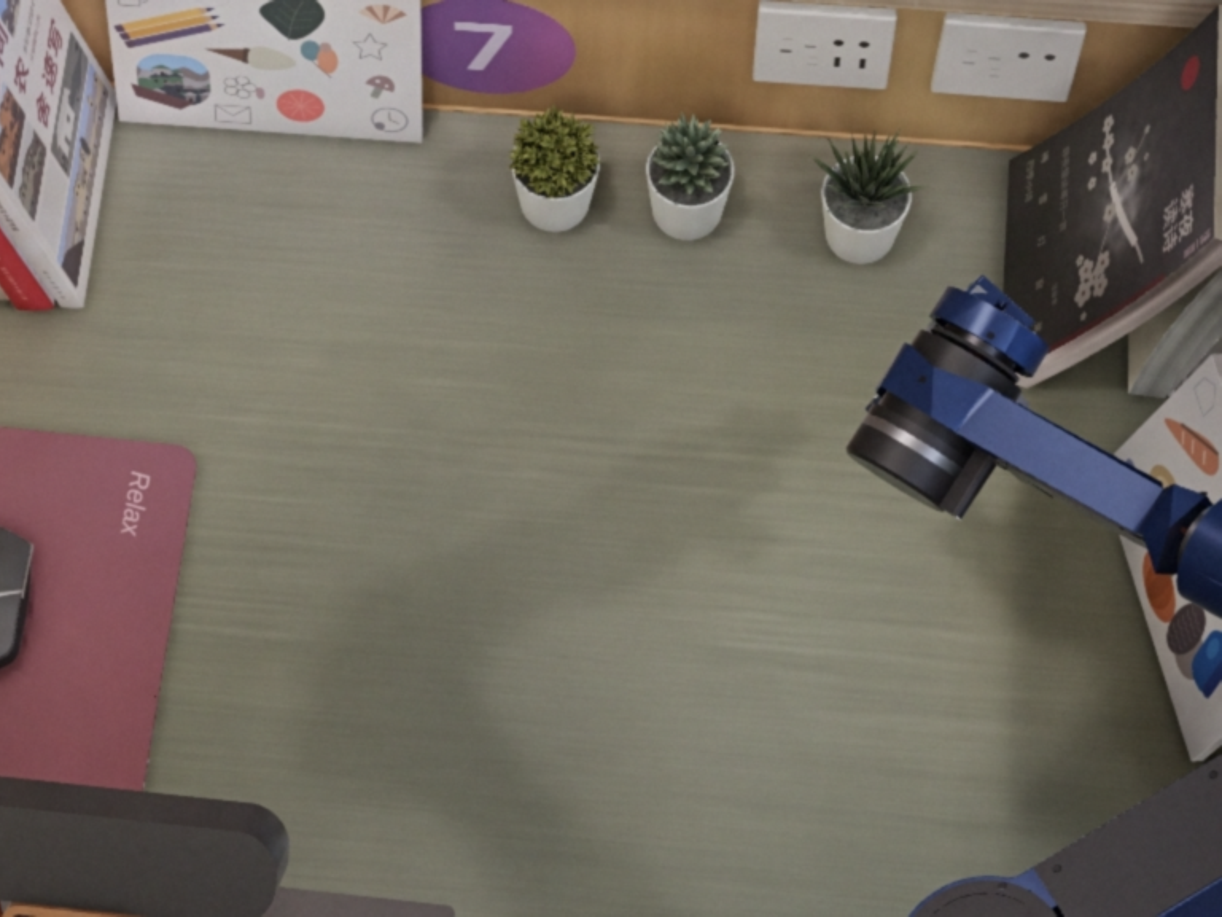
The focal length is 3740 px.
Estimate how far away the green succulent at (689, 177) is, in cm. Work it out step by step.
Real span: about 5.7 cm
Opposite edges: (646, 164), (728, 190)
Span in pixels = sqrt((728 - 646)^2 + (190 - 164)^2) = 86 px
Depth = focal length * real span / span in pixels = 3740 * 5.7 / 86 = 247.9 cm
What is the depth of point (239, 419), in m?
2.454
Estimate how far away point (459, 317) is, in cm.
248.2
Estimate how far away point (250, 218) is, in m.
2.519
